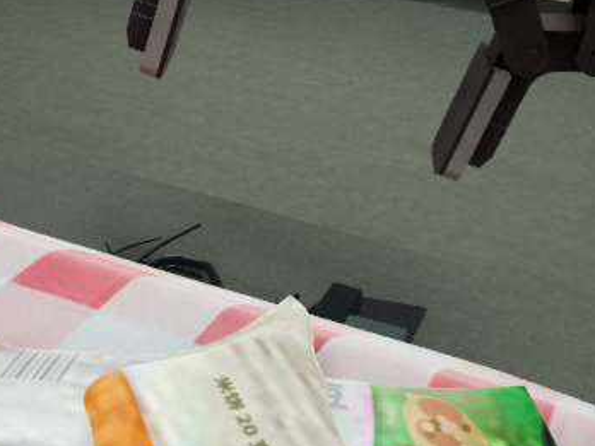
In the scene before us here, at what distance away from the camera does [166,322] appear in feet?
1.146

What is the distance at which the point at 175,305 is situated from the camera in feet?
1.177

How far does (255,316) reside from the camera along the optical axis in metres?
0.358

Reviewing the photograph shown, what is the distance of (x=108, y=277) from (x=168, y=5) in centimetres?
14.7

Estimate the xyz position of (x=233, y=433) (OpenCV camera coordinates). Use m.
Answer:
(-0.017, 0.056, 0.256)

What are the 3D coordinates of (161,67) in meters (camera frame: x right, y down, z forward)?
(-0.039, -0.044, 0.266)

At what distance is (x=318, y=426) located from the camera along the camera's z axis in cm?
26.4

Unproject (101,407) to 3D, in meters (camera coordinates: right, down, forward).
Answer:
(-0.056, 0.053, 0.273)

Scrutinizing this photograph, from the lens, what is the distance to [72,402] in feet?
0.913

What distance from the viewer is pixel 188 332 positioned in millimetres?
345

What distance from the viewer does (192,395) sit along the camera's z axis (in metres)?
0.270

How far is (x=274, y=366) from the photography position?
286 millimetres

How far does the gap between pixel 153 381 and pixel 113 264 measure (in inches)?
5.01

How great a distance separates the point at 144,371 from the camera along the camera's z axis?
0.283 meters
